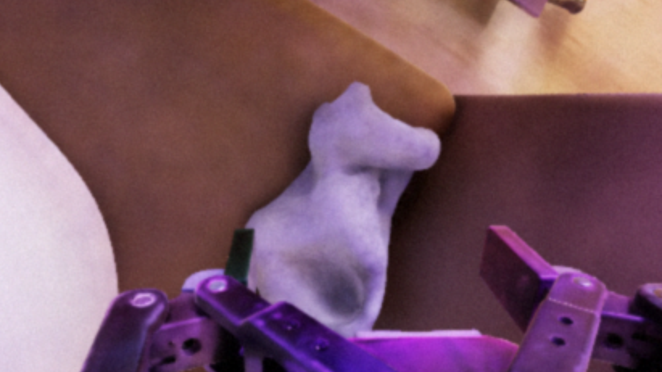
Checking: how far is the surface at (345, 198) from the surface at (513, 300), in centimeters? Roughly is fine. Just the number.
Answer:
14
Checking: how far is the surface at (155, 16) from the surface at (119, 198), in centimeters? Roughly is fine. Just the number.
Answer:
12
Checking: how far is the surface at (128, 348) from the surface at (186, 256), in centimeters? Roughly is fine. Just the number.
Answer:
23
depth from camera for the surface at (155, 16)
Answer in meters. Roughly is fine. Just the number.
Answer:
0.28
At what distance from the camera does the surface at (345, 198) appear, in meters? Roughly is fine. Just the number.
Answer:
0.27
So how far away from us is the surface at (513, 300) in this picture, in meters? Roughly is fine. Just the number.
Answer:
0.14
